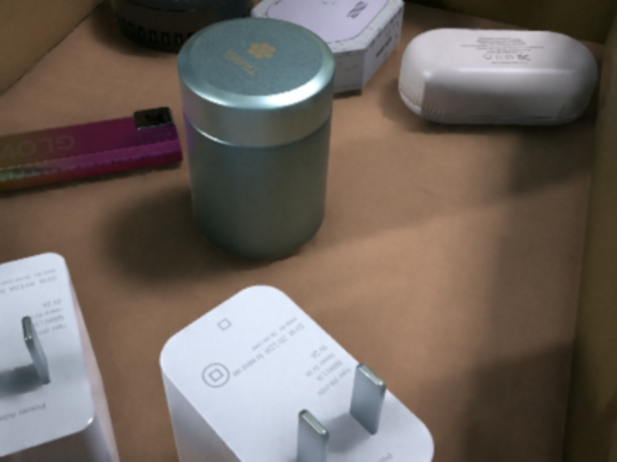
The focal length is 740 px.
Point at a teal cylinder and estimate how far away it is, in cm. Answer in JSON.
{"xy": [268, 192], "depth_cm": 21.3}
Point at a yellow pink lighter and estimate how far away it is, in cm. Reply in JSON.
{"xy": [127, 134], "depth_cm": 25.8}
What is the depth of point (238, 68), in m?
0.199
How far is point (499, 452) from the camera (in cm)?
19.6
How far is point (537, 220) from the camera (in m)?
0.258
